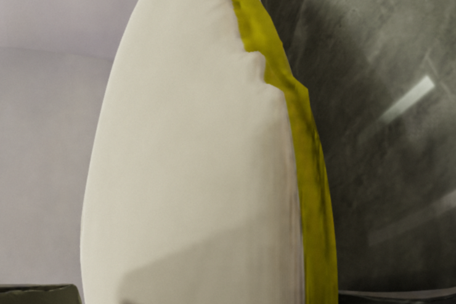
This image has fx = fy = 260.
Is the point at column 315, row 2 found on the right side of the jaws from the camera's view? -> yes
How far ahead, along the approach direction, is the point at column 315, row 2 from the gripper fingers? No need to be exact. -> 9 cm
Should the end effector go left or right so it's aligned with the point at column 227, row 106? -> right
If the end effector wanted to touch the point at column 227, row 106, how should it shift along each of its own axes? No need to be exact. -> 1 cm right; 6 cm up; 1 cm forward
